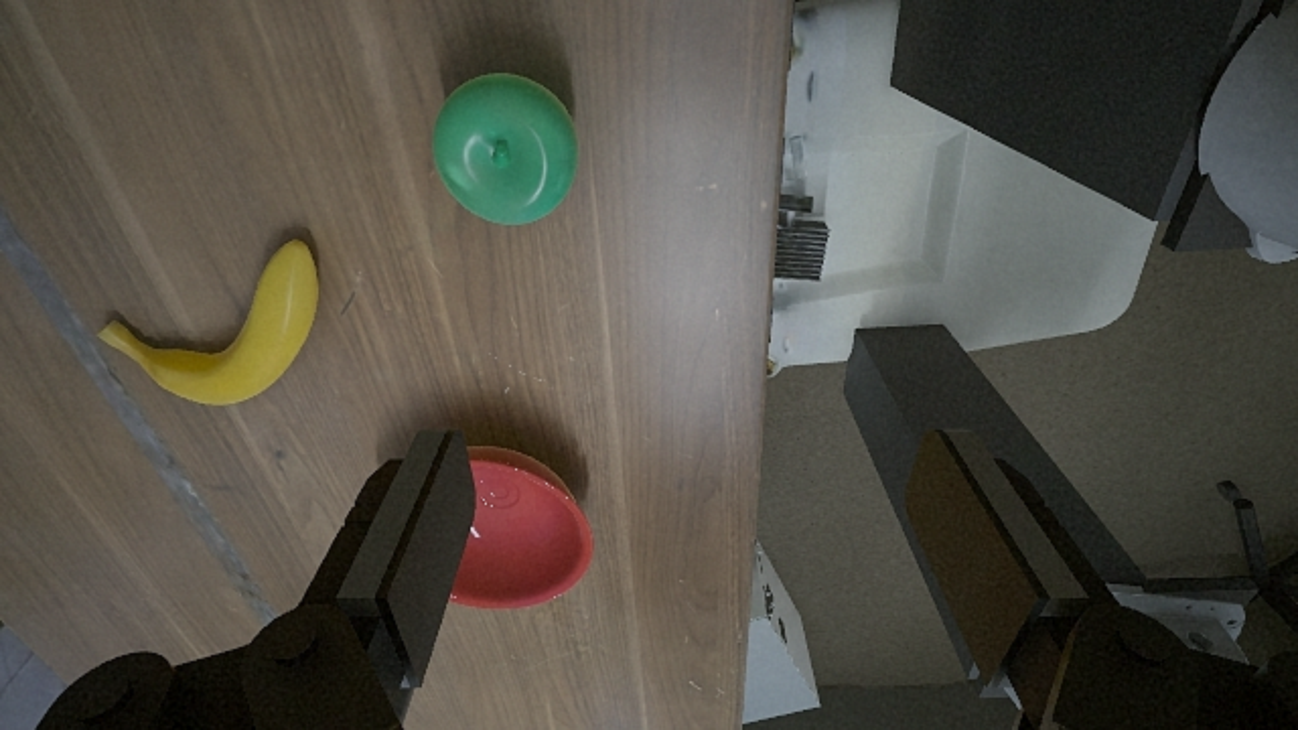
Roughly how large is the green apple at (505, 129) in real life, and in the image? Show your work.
Actual size ≈ 6.8 cm
Endpoints: (505, 73), (505, 225)
Size in pixels = 225 - 73 = 152 px
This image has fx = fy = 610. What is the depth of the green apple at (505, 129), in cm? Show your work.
Distance from the camera = focal length * actual size / size in pixels = 610 * 6.8 / 152 = 27.3 cm
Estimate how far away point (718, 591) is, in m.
0.561
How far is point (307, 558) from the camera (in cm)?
54.2
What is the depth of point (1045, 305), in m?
0.953
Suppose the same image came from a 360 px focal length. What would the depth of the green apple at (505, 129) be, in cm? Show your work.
Distance from the camera = focal length * actual size / size in pixels = 360 * 6.8 / 152 = 16.1 cm
